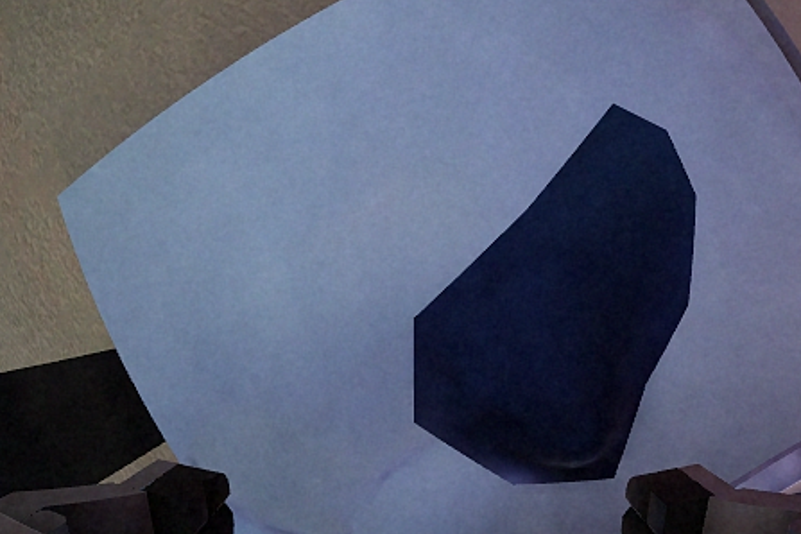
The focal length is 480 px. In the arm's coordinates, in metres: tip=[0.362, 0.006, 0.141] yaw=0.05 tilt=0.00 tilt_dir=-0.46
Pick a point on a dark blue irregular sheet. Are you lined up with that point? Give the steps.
Dark blue irregular sheet: at (594, 257)
Spot straight below the gripper: (428, 363)
Error right in the image ≈ 0.085 m
Error up in the image ≈ 0.054 m
Image right, in the arm's axes = (cos(yaw), sin(yaw)) = (cos(0.05), sin(0.05)) = (0.999, 0.050)
Image up, in the arm's axes = (-sin(yaw), cos(yaw)) = (-0.050, 0.999)
Move = error right × image right + error up × image up = 0.085 × (0.999, 0.050) + 0.054 × (-0.050, 0.999) = (0.082, 0.058) m
New position = tip + move = (0.362, 0.006) + (0.082, 0.058) = (0.444, 0.064) m
Distance to move = √(0.082² + 0.058²) = 0.100 m
Lined up (within 0.02 m)? 0.100 ≥ 0.02, so no
